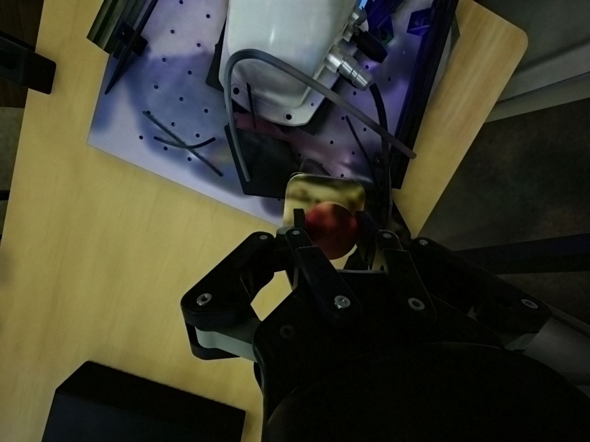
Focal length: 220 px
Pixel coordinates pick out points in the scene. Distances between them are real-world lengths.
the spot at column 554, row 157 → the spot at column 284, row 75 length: 74.8 inches
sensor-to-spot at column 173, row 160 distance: 14.0 inches
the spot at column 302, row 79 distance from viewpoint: 8.2 inches
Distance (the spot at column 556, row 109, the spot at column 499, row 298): 76.5 inches
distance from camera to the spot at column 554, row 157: 51.2 inches
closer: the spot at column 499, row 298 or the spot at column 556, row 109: the spot at column 499, row 298
